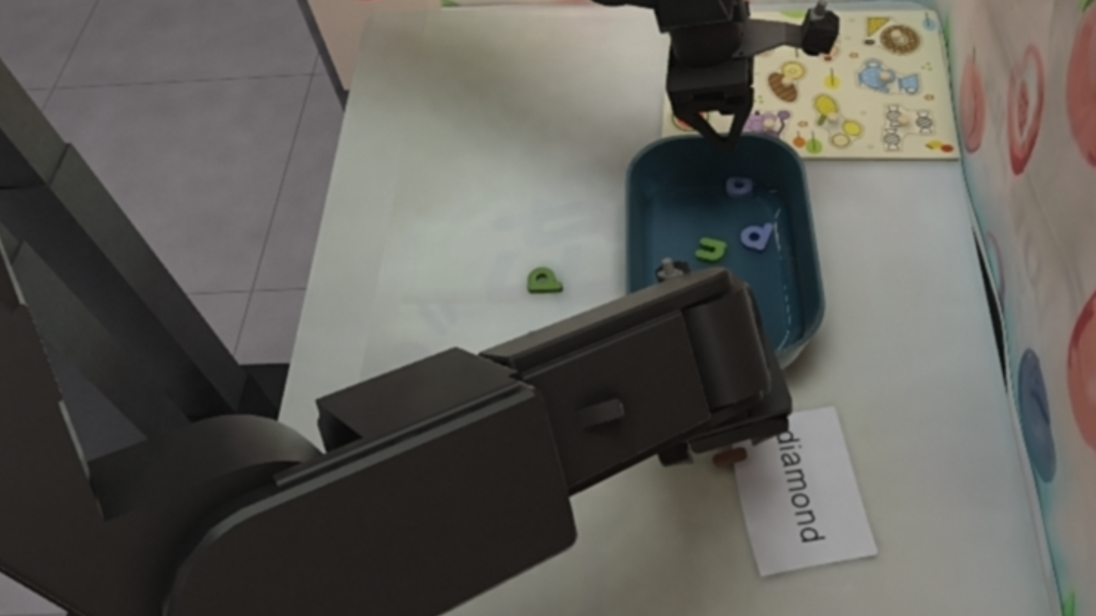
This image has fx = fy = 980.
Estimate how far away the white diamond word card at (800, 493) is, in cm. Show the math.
Physical size ≈ 9.2 cm
Edge pixels: (743, 511), (855, 477)
Size in pixels = √((855 − 743)² + (511 − 477)²) = 117 px
Distance from the camera = focal length × physical size ÷ size in pixels = 980 × 9.2 ÷ 117 = 77.1 cm
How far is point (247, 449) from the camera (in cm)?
40.2
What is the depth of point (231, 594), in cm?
36.3
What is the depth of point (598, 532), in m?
0.75
